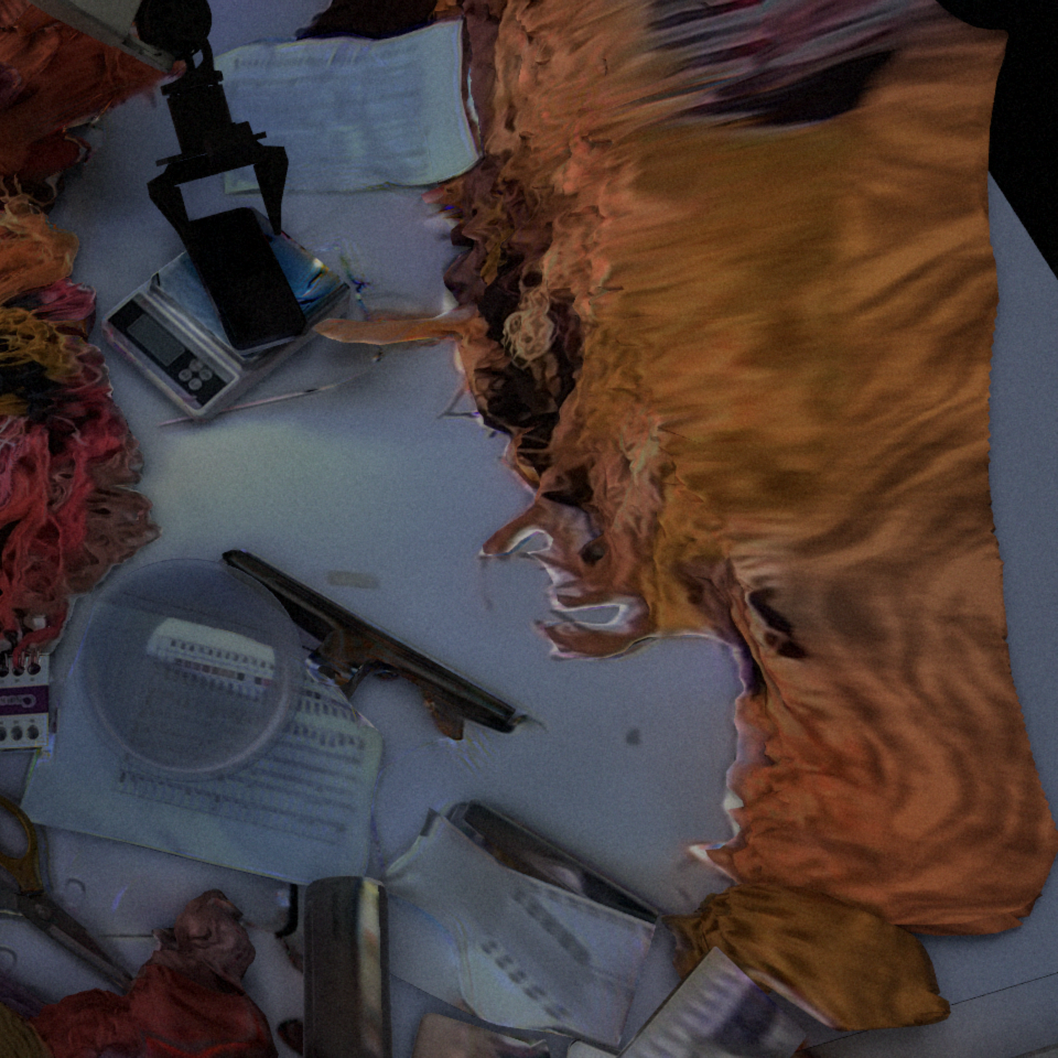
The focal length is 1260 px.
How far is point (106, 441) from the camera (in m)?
1.216
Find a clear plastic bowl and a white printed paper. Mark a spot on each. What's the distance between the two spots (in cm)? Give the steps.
Clear plastic bowl: at (142, 721), depth ≈ 110.5 cm
White printed paper: at (477, 946), depth ≈ 101.5 cm
Offset in the image plane ≈ 33.1 cm
Depth offset = 110.5 - 101.5 = 9.0 cm
Distance = sqrt(offset in the image plane^2 + depth offset^2) = sqrt(33.1^2 + 9.0^2) = 34.3 cm
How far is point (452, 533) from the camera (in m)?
1.220
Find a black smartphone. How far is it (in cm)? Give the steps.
Location: (227, 244)
Edges: (208, 296), (278, 264)
Span in the image = sqrt((278 - 208)^2 + (296 - 264)^2) = 77 px
Physical span ≈ 8.3 cm
Distance = focal length * physical span / span in the image = 1260 * 8.3 / 77 = 135.8 cm
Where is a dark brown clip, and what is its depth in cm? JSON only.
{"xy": [373, 648], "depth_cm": 113.0}
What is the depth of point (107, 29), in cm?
116.5
